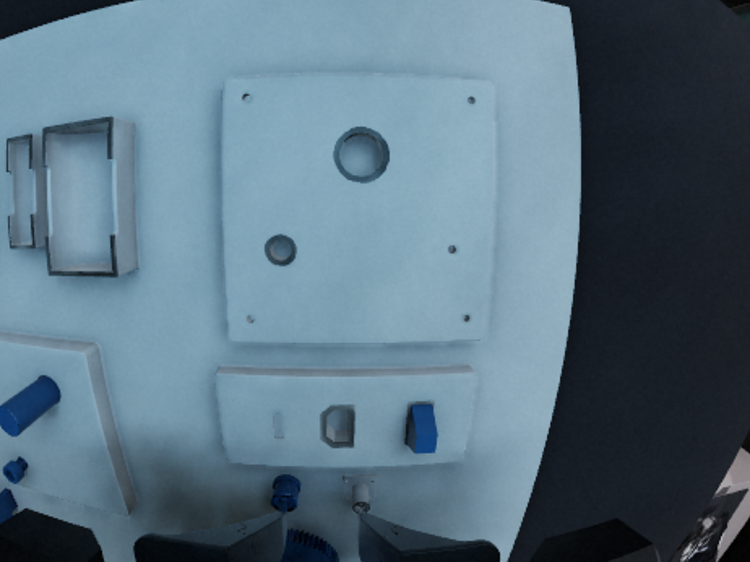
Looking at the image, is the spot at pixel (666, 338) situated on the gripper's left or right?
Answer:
right
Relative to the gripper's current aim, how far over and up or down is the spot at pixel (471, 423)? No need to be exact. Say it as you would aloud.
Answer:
seven centimetres to the right, then three centimetres up
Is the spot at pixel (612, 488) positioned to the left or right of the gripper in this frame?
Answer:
right
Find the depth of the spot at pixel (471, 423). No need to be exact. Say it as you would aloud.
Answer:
eighteen centimetres
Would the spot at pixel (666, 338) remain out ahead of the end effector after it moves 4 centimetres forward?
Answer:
no
